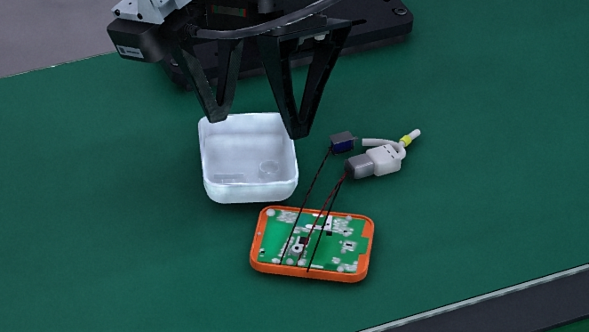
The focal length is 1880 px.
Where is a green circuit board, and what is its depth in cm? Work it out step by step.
Location: (332, 256)
Opposite edges: (254, 236), (370, 250)
Span in pixels = sqrt((370 - 254)^2 + (250 - 236)^2) = 117 px
True span: about 7.8 cm
Depth = focal length * true span / span in pixels = 1880 * 7.8 / 117 = 125.3 cm
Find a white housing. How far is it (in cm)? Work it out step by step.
Location: (241, 174)
Opposite edges: (201, 160), (295, 154)
Span in pixels = sqrt((295 - 201)^2 + (160 - 154)^2) = 94 px
True span: about 6.6 cm
Depth = focal length * true span / span in pixels = 1880 * 6.6 / 94 = 132.0 cm
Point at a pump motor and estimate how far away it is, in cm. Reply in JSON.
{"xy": [388, 161], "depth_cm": 131.5}
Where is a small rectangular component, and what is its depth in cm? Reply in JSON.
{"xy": [344, 141], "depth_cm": 133.7}
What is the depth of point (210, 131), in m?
1.339
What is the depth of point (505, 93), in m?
1.403
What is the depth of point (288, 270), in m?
1.228
